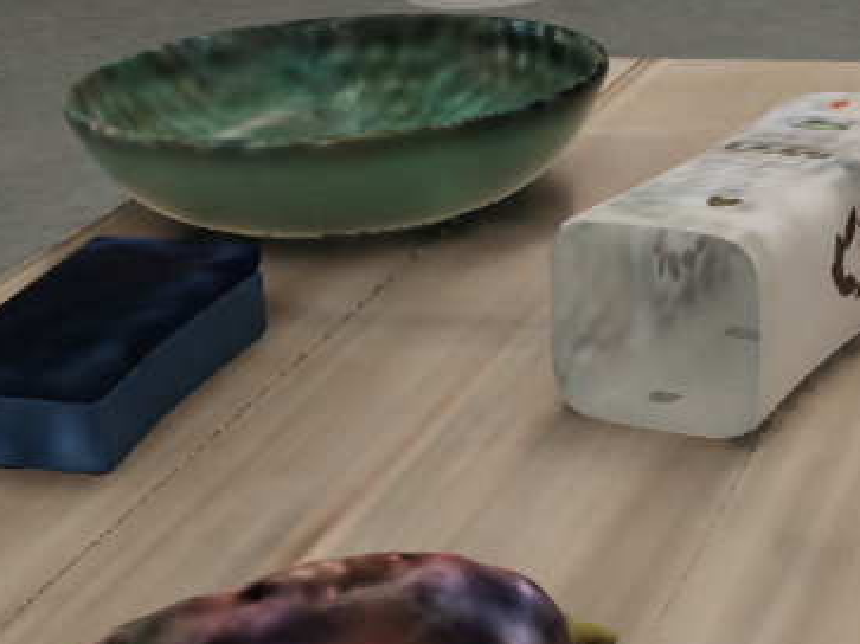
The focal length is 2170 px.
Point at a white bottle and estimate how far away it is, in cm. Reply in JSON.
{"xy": [768, 278], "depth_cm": 57.3}
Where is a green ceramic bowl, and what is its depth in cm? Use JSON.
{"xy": [351, 157], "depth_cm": 73.1}
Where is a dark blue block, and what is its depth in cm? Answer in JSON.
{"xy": [117, 339], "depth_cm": 61.8}
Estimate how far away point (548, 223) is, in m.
0.793
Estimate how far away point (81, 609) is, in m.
0.533
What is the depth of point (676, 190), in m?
0.606
